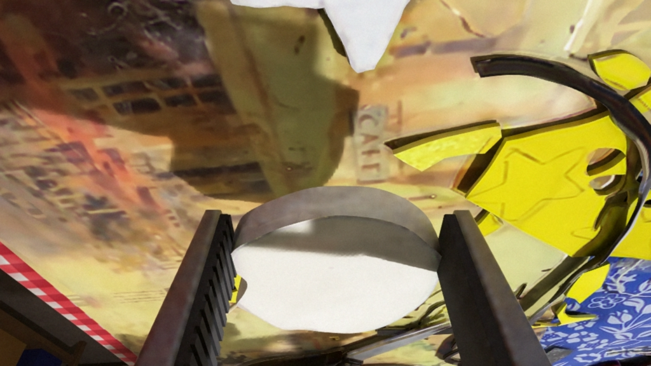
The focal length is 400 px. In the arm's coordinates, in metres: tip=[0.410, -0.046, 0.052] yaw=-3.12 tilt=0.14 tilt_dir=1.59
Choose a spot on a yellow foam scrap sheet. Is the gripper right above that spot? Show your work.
Yellow foam scrap sheet: pixel (513, 185)
Going straight down, the gripper lands at: (334, 127)
Offset right in the image ≈ 0.079 m
Offset up in the image ≈ -0.028 m
Image right, in the arm's axes = (cos(yaw), sin(yaw)) = (cos(-3.12), sin(-3.12)) = (-1.000, -0.022)
Image up, in the arm's axes = (-sin(yaw), cos(yaw)) = (0.022, -1.000)
Move = offset right · image right + offset up · image up = 0.079 · (-1.000, -0.022) + (-0.028) · (0.022, -1.000) = (-0.080, 0.026) m
New position = tip + move = (0.410, -0.046) + (-0.080, 0.026) = (0.330, -0.020) m
Length of the move = √((-0.080)² + 0.026²) = 0.084 m
Lined up (within 0.02 m)? 0.084 ≥ 0.02, so no
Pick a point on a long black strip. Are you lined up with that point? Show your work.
Long black strip: pixel (532, 67)
Going straight down, the gripper lands at: (334, 127)
Offset right in the image ≈ 0.069 m
Offset up in the image ≈ 0.028 m
Image right, in the arm's axes = (cos(yaw), sin(yaw)) = (cos(-3.12), sin(-3.12)) = (-1.000, -0.022)
Image up, in the arm's axes = (-sin(yaw), cos(yaw)) = (0.022, -1.000)
Move = offset right · image right + offset up · image up = 0.069 · (-1.000, -0.022) + 0.028 · (0.022, -1.000) = (-0.068, -0.030) m
New position = tip + move = (0.410, -0.046) + (-0.068, -0.030) = (0.342, -0.076) m
Length of the move = √((-0.068)² + (-0.030)²) = 0.074 m
Lined up (within 0.02 m)? 0.074 ≥ 0.02, so no
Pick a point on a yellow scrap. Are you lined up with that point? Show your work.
Yellow scrap: pixel (627, 68)
Going straight down, the gripper lands at: (334, 127)
Offset right in the image ≈ 0.102 m
Offset up in the image ≈ 0.028 m
Image right, in the arm's axes = (cos(yaw), sin(yaw)) = (cos(-3.12), sin(-3.12)) = (-1.000, -0.022)
Image up, in the arm's axes = (-sin(yaw), cos(yaw)) = (0.022, -1.000)
Move = offset right · image right + offset up · image up = 0.102 · (-1.000, -0.022) + 0.028 · (0.022, -1.000) = (-0.101, -0.030) m
New position = tip + move = (0.410, -0.046) + (-0.101, -0.030) = (0.309, -0.076) m
Length of the move = √((-0.101)² + (-0.030)²) = 0.105 m
Lined up (within 0.02 m)? 0.105 ≥ 0.02, so no
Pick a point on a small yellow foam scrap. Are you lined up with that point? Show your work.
Small yellow foam scrap: pixel (483, 140)
Going straight down, the gripper lands at: (334, 127)
Offset right in the image ≈ 0.060 m
Offset up in the image ≈ -0.004 m
Image right, in the arm's axes = (cos(yaw), sin(yaw)) = (cos(-3.12), sin(-3.12)) = (-1.000, -0.022)
Image up, in the arm's axes = (-sin(yaw), cos(yaw)) = (0.022, -1.000)
Move = offset right · image right + offset up · image up = 0.060 · (-1.000, -0.022) + (-0.004) · (0.022, -1.000) = (-0.060, 0.003) m
New position = tip + move = (0.410, -0.046) + (-0.060, 0.003) = (0.350, -0.043) m
Length of the move = √((-0.060)² + 0.003²) = 0.060 m
Lined up (within 0.02 m)? 0.060 ≥ 0.02, so no
